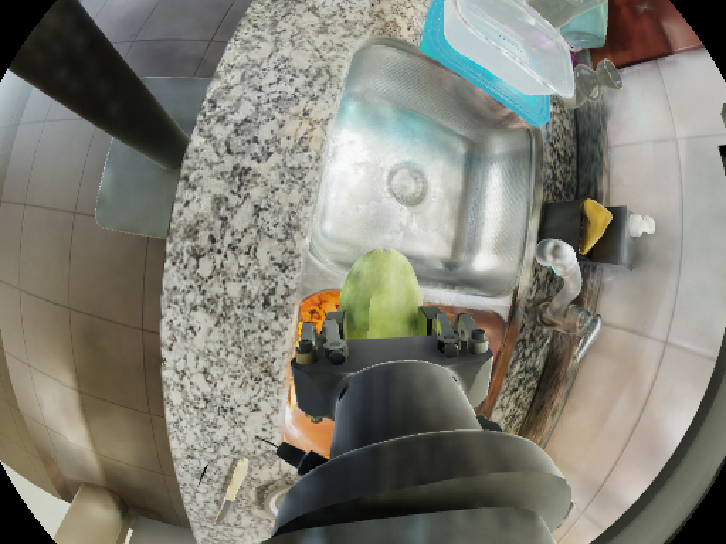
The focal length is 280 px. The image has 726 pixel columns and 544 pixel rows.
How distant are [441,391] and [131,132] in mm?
684

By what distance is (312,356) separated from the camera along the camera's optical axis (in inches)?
4.56

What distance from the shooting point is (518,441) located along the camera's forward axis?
0.133ft

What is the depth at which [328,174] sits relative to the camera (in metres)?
0.445

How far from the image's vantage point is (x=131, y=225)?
27.08 inches

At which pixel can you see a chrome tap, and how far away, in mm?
[576, 325], 325 mm

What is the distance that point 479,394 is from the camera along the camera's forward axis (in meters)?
0.112

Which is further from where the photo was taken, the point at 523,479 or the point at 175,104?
the point at 175,104

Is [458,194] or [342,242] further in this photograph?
[458,194]

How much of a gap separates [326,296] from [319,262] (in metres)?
0.149

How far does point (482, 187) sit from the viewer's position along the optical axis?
50.9 cm

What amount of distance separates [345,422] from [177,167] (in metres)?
0.937

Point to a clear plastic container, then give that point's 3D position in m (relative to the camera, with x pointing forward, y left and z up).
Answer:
(523, 72), at (0.277, -0.222, 0.275)

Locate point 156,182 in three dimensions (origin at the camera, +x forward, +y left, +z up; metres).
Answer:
(0.699, 0.656, 0.286)

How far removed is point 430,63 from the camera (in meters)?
0.328

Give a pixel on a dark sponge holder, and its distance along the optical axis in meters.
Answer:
[565,213], 0.343 meters

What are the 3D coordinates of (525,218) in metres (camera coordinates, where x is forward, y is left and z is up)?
(0.399, -0.262, 0.086)

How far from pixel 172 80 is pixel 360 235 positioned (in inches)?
35.63

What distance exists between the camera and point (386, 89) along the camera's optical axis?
41.4 cm

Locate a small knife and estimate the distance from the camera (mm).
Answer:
(230,500), 288 mm

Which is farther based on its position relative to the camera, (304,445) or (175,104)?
(175,104)

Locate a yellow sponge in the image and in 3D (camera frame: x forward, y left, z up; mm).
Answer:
(597, 225), at (295, -328, 64)
